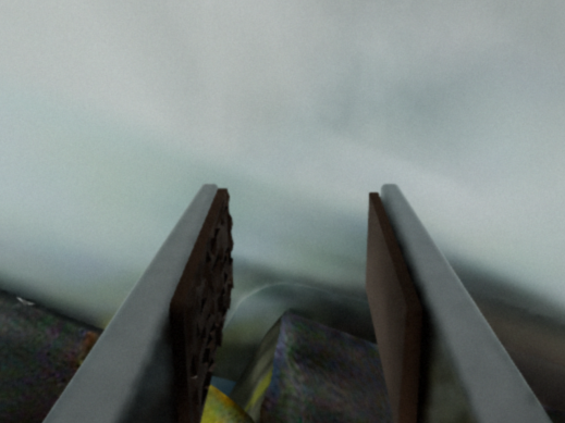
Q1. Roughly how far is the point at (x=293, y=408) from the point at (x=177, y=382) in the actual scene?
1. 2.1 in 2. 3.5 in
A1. 2

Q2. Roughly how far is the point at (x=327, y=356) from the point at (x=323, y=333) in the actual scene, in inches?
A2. 0.3 in

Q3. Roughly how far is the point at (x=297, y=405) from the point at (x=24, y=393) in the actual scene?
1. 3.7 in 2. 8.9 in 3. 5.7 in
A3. 1

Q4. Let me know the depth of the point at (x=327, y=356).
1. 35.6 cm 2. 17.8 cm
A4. 2

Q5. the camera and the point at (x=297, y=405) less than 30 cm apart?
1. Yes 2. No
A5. 1

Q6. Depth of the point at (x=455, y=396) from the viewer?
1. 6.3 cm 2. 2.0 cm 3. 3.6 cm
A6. 1

